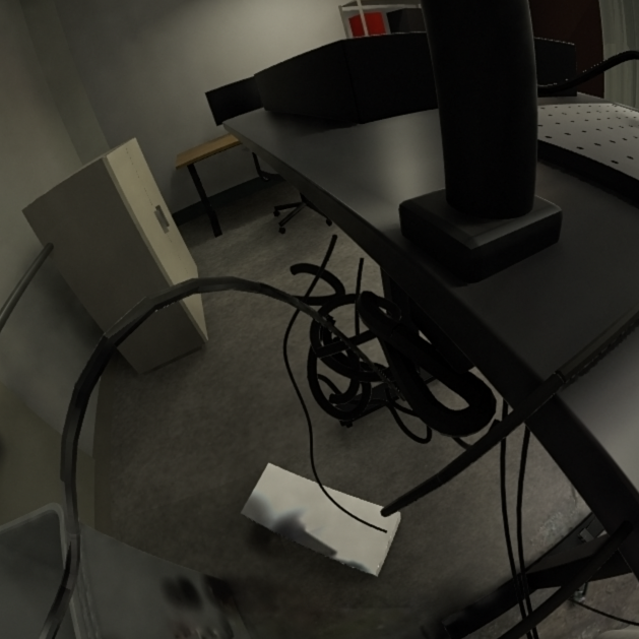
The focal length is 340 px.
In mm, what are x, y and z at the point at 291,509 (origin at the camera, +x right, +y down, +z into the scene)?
(-88, 592, 930)

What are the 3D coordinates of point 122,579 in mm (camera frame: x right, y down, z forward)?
(-395, 524, 447)

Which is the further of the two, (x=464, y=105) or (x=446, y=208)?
(x=446, y=208)

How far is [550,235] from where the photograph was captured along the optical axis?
98 millimetres

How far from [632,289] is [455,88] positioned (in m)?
0.086

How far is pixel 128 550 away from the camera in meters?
0.538

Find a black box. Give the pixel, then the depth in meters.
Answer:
(385, 74), 0.272 meters

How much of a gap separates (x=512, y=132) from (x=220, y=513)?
1.313 m

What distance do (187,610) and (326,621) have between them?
16.72 inches

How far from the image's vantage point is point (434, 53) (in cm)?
7.4

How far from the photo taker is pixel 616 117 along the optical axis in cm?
19.8

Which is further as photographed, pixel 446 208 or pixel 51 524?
pixel 51 524

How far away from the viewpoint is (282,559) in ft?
2.945

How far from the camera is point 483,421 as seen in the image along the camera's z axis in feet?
0.386

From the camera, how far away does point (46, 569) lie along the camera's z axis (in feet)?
1.551

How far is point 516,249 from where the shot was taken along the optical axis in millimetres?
96

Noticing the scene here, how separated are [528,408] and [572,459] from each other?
0.068 feet

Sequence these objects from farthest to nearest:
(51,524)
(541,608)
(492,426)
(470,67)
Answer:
(51,524)
(492,426)
(470,67)
(541,608)
